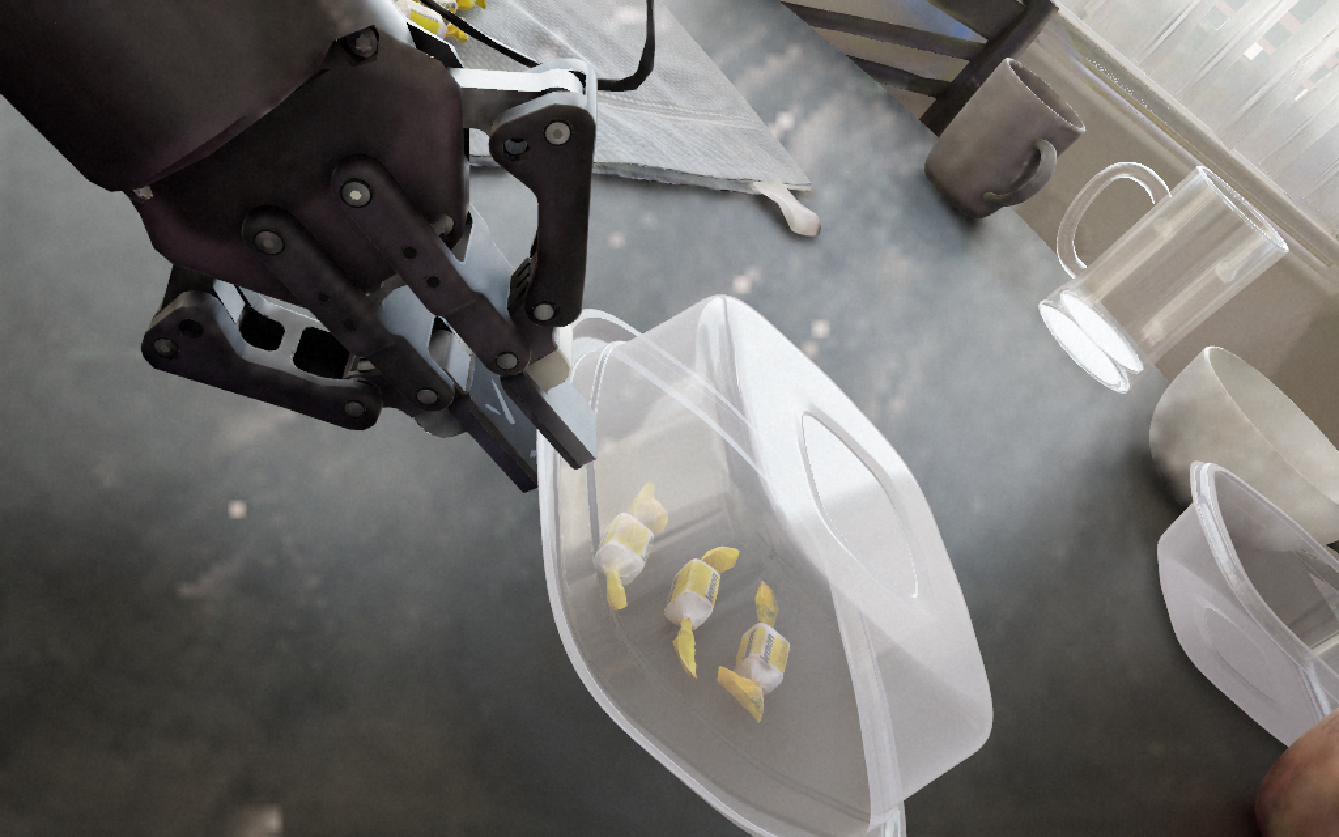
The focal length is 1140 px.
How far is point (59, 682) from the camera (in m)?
0.239
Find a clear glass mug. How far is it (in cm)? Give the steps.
Position in the image: (1139, 284)
Edge pixels: (1052, 335), (1226, 183)
Size in the image = sqrt((1226 - 1052)**2 + (335 - 183)**2) = 231 px
True size ~ 17.1 cm
Depth = focal length * true size / size in the image = 1140 * 17.1 / 231 = 84.4 cm
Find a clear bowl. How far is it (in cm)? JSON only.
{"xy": [700, 513], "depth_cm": 28.6}
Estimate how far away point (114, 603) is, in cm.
25.8
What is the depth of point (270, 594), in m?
0.285
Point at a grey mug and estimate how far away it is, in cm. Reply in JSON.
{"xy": [1017, 111], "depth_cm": 89.1}
